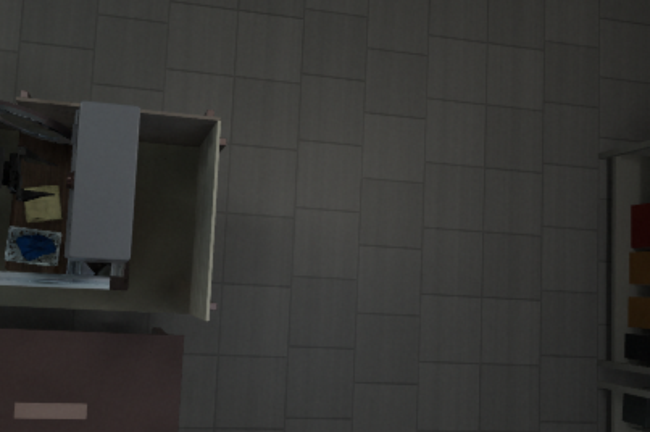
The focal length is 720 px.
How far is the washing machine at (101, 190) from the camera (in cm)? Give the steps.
Real size ≈ 38.3 cm
Opposite edges: (96, 262), (109, 103)
Apparent size = √((109 - 96)² + (262 - 103)²) = 160 px
Distance = focal length · real size / apparent size = 720 · 38.3 / 160 = 172.3 cm
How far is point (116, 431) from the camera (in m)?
2.265
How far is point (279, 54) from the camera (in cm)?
326.4
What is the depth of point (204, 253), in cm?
208.0
